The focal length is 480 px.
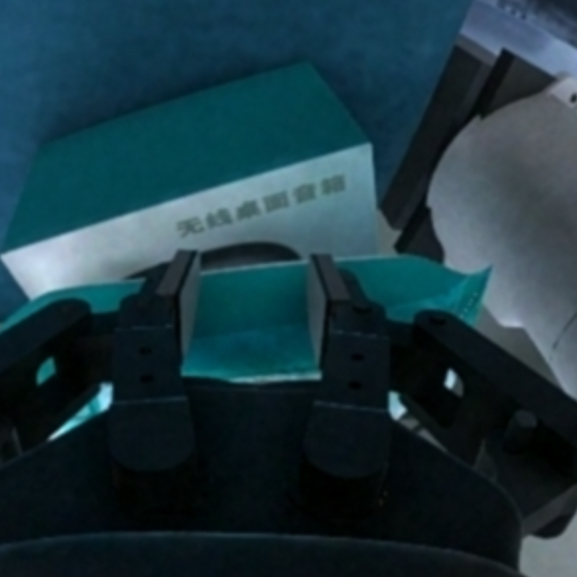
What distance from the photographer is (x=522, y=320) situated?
273mm

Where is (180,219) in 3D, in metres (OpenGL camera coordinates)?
(-0.043, 0.027, -0.185)

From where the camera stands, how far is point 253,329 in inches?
5.96

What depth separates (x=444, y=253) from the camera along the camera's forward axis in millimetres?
367

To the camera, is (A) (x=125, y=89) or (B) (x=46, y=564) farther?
(A) (x=125, y=89)

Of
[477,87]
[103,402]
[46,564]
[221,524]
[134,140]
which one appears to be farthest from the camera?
[477,87]

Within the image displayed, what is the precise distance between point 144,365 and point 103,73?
0.200 meters

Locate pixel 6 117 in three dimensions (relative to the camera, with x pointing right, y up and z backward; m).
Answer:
(-0.156, 0.091, -0.222)

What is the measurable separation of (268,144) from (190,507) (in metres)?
0.159

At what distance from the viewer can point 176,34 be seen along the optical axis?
0.708 ft

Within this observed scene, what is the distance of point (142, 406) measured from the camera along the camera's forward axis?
0.223 feet

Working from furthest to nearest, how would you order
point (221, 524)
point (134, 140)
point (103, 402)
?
point (134, 140) > point (103, 402) > point (221, 524)

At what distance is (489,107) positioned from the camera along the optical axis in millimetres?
278

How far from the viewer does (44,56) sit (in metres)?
0.205

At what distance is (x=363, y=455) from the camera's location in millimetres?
62

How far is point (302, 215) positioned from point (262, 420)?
12.9cm

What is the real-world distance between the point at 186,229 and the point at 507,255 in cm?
19.0

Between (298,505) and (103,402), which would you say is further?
(103,402)

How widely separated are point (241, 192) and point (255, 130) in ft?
0.121

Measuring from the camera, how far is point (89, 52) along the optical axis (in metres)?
0.210

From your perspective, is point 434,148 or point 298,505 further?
point 434,148

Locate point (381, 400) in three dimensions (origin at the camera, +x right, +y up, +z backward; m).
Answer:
(0.015, -0.019, -0.077)

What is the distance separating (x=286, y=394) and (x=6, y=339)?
6.0cm
